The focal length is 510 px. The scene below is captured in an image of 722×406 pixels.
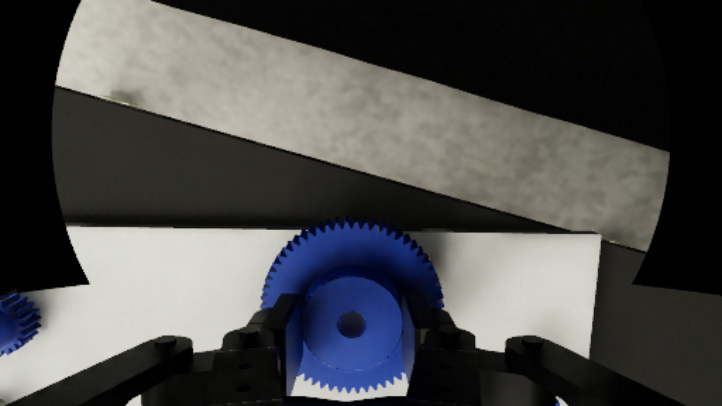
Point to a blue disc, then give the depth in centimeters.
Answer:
(327, 268), 16.9 centimeters

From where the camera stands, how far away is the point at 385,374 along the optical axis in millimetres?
178

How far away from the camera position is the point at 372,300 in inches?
6.34

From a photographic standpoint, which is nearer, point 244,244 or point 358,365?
point 358,365

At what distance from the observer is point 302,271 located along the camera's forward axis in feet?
0.556

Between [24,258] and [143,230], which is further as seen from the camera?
[143,230]

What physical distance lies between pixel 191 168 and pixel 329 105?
0.946 metres

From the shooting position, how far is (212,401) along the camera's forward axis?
0.265 feet

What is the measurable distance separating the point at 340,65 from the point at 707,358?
3.227ft

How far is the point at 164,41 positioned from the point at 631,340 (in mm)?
1113

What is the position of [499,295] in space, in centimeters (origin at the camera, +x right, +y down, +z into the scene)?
(5.5, 3.6, 20.0)

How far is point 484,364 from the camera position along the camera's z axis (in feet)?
0.390

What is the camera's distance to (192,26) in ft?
3.575

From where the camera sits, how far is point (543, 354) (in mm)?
112

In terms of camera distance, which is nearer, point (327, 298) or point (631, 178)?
point (327, 298)

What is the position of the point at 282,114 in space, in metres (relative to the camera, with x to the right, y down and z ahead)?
(-0.174, -0.196, 1.124)

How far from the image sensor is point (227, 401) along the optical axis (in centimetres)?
8.1

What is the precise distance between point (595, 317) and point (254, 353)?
161mm
